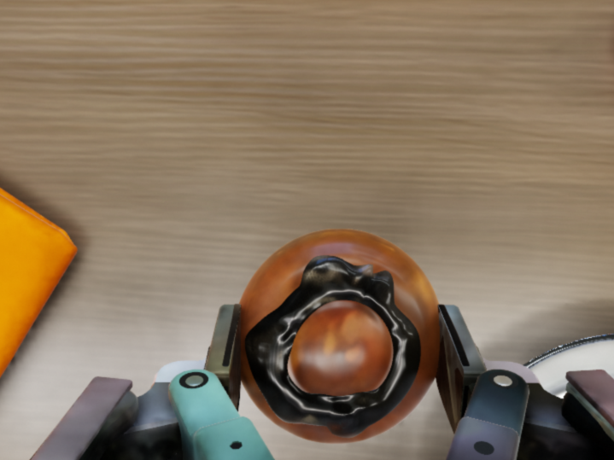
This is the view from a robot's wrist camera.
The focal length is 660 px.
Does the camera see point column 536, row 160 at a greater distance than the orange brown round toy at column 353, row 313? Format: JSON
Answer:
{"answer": true}
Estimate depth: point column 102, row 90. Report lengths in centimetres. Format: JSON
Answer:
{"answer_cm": 27.2}
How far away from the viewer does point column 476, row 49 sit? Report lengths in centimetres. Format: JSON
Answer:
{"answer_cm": 26.6}
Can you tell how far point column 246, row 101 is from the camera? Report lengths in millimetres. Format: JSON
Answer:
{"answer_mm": 271}
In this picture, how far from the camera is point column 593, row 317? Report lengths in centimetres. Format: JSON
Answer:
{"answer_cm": 27.4}
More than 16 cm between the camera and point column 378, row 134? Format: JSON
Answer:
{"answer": true}
